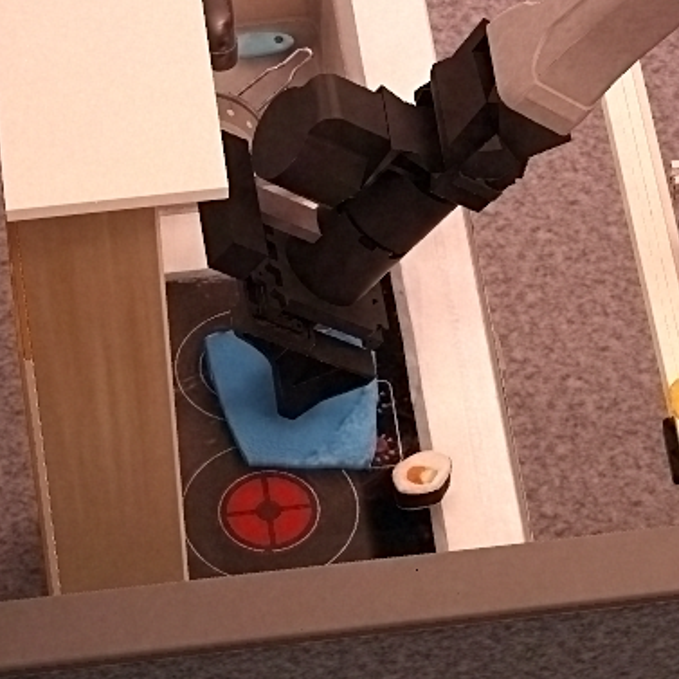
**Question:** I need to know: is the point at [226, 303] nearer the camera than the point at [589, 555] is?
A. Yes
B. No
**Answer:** B.

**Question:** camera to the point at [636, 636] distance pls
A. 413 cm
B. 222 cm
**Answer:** B.

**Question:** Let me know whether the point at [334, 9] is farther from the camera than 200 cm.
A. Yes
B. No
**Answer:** A.

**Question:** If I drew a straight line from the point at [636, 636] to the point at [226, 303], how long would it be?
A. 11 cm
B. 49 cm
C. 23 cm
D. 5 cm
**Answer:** B.

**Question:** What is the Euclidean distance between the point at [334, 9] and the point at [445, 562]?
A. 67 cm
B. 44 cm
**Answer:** A.

